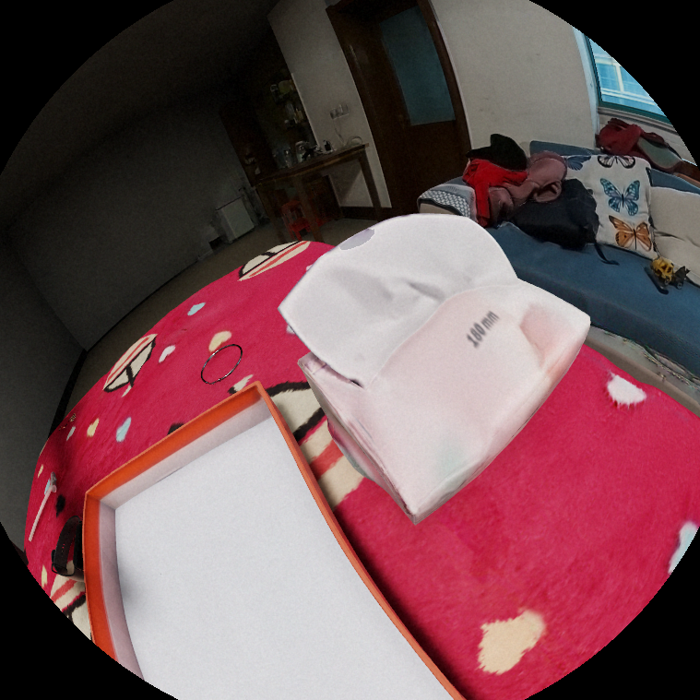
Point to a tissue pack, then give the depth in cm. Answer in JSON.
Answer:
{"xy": [471, 355], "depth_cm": 8.8}

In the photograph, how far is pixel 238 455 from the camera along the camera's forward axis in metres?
0.153

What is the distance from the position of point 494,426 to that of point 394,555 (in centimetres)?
7.1

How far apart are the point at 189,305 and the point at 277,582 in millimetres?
406

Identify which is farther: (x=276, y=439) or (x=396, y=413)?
(x=276, y=439)

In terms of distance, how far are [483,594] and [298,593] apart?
82 mm

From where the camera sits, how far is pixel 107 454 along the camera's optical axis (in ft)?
0.638

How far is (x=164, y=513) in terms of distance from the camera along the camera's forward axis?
0.426 feet

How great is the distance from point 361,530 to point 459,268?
0.128 meters

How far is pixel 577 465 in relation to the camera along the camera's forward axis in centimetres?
9.0

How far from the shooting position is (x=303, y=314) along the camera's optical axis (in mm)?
102

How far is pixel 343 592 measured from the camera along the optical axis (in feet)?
0.281

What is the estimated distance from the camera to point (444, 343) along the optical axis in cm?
9.0

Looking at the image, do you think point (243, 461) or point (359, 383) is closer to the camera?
point (359, 383)

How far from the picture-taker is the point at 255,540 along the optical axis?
0.112m

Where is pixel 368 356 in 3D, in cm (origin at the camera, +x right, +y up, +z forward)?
(0.7, -0.2, 9.6)

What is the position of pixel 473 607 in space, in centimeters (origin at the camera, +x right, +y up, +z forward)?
(4.9, -10.2, 6.3)
